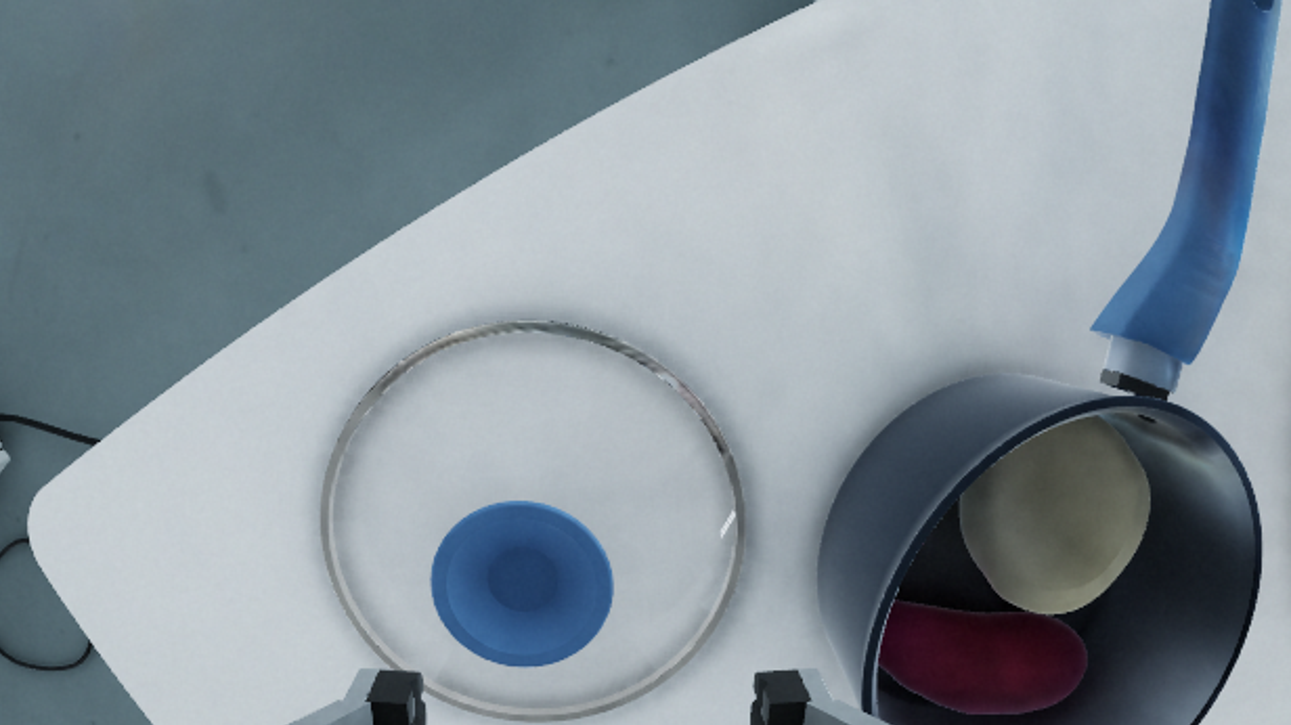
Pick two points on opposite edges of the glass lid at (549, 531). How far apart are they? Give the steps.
Physical size ≈ 16.6 cm
Edges: (358, 404), (710, 639)
Size in the image = √((710 - 358)² + (639 - 404)²) = 423 px
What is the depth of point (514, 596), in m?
0.275
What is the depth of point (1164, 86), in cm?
27.5
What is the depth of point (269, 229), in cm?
101.3
